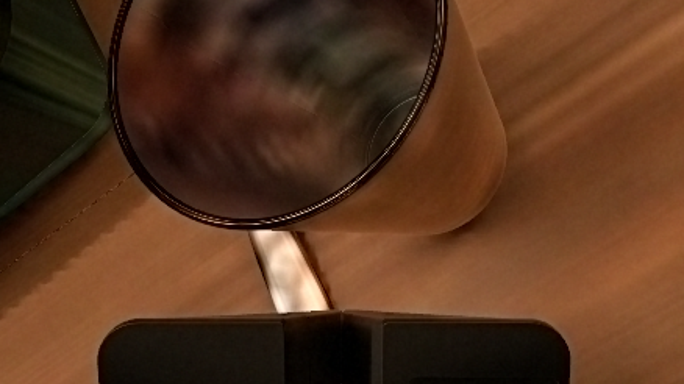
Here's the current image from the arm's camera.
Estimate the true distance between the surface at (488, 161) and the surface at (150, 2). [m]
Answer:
0.09 meters
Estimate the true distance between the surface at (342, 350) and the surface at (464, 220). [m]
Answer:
0.07 meters
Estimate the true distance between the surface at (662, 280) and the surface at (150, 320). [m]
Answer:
0.15 meters
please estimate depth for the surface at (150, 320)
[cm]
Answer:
It's roughly 13 centimeters from the lens.
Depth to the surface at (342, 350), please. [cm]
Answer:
About 19 centimeters.
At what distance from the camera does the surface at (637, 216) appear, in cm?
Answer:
I'd estimate 23 centimeters.
